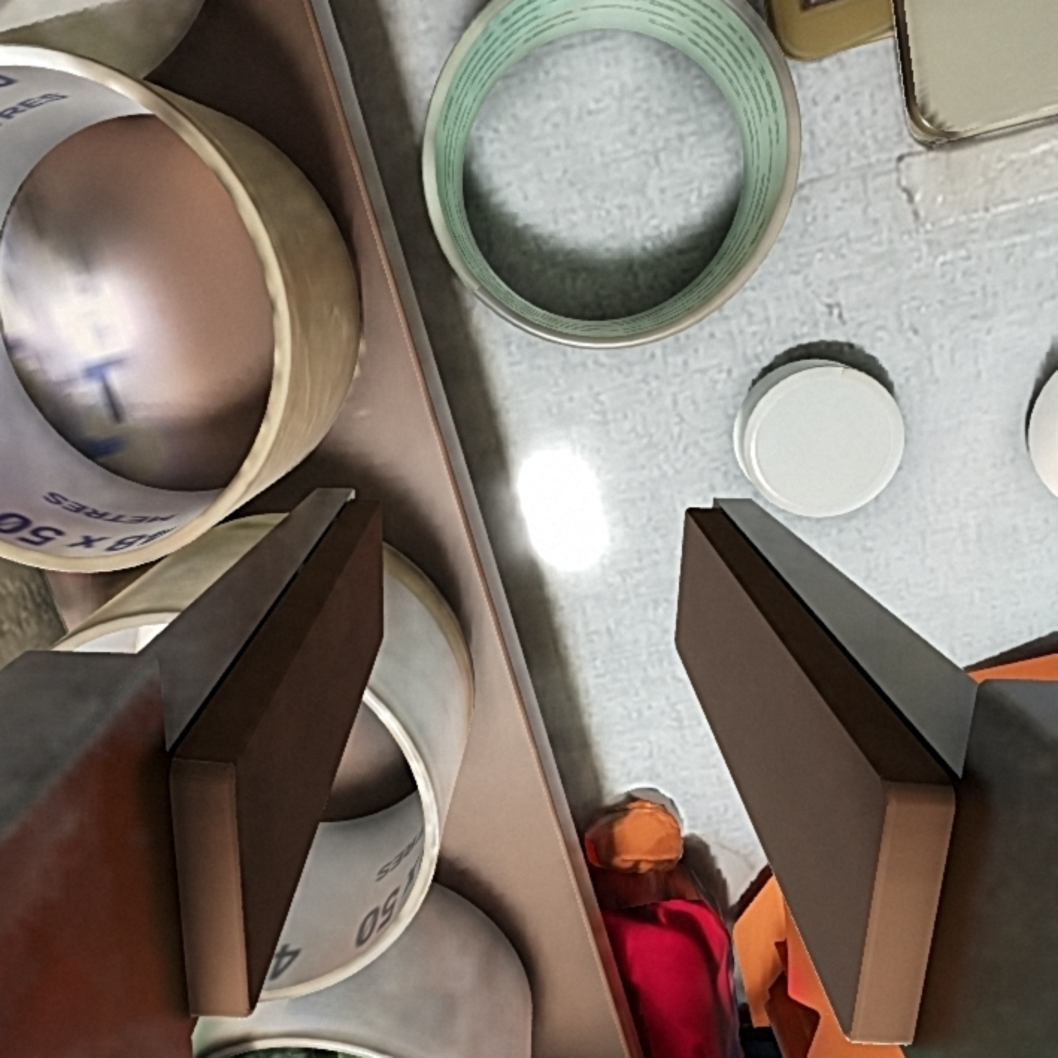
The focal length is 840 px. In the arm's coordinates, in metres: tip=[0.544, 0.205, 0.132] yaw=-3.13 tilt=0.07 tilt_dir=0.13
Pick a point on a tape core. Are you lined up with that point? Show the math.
Tape core: pixel (734, 45)
Where the gripper would land: (554, 371)
Gap right in the picture ≈ 0.037 m
Gap up in the picture ≈ 0.078 m
Picture right, in the arm's axes = (cos(yaw), sin(yaw)) = (cos(-3.13), sin(-3.13)) = (-1.000, -0.012)
Picture up, in the arm's axes = (-sin(yaw), cos(yaw)) = (0.012, -1.000)
Move = gap right × picture right + gap up × picture up = 0.037 × (-1.000, -0.012) + 0.078 × (0.012, -1.000) = (-0.036, -0.078) m
New position = tip + move = (0.544, 0.205) + (-0.036, -0.078) = (0.508, 0.127) m
Distance to move = √((-0.036)² + (-0.078)²) = 0.086 m
Lined up (within 0.02 m)? 0.086 ≥ 0.02, so no
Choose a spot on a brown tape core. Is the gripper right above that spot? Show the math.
Brown tape core: pixel (0, 505)
Where the gripper would land: (554, 371)
Gap right in the picture ≈ -0.100 m
Gap up in the picture ≈ -0.014 m
Picture right, in the arm's axes = (cos(yaw), sin(yaw)) = (cos(-3.13), sin(-3.13)) = (-1.000, -0.012)
Picture up, in the arm's axes = (-sin(yaw), cos(yaw)) = (0.012, -1.000)
Move = gap right × picture right + gap up × picture up = -0.100 × (-1.000, -0.012) + (-0.014) × (0.012, -1.000) = (0.100, 0.015) m
New position = tip + move = (0.544, 0.205) + (0.100, 0.015) = (0.644, 0.220) m
Distance to move = √(0.100² + 0.015²) = 0.101 m
Lined up (within 0.02 m)? 0.101 ≥ 0.02, so no
